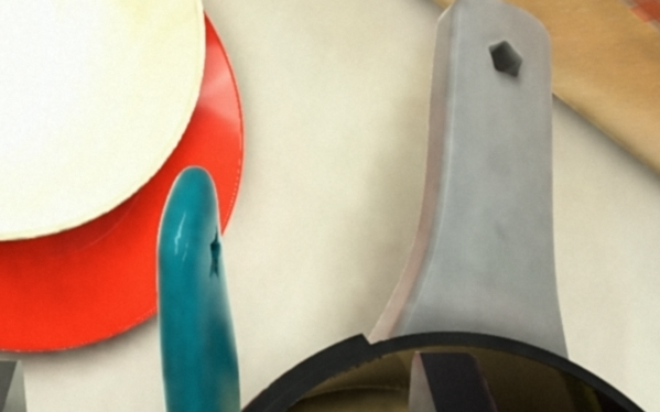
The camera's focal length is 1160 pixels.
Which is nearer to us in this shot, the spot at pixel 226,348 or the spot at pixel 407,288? The spot at pixel 226,348.
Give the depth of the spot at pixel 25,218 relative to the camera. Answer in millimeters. 212 mm.
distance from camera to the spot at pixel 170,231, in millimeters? 115 mm.
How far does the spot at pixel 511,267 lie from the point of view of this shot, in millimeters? 209 mm.
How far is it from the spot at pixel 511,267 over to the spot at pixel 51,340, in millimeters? 91 mm.
